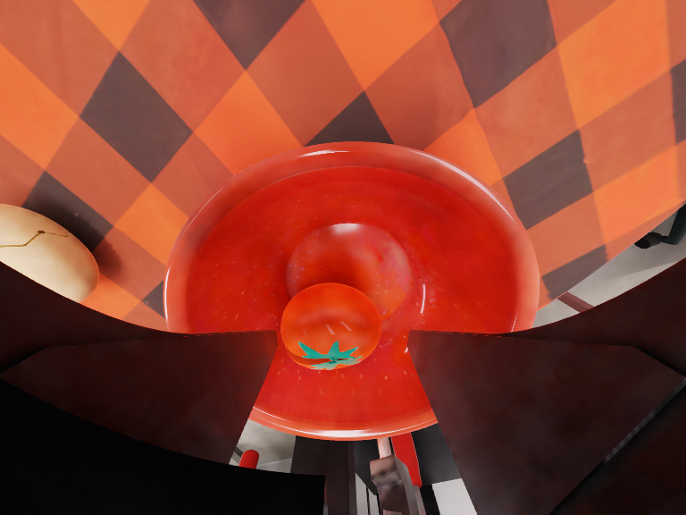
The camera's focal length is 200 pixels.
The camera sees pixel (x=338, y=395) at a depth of 14.1 centimeters.
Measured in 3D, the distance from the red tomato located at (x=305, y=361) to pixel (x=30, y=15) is 20.2 centimeters.
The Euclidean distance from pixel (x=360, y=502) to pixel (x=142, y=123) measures 208.8 centimeters.
